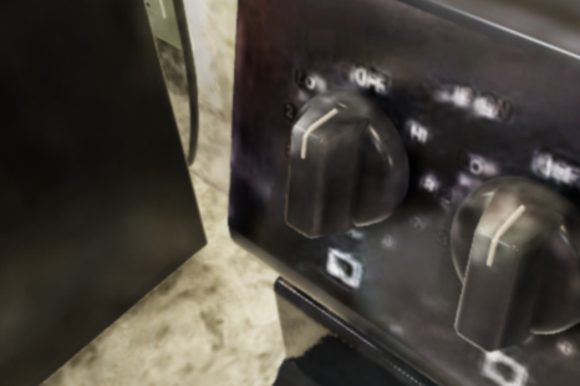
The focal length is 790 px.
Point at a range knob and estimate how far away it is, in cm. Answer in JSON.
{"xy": [336, 182], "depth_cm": 27.1}
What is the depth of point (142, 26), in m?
0.469
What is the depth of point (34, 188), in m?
0.451
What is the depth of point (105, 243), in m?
0.513
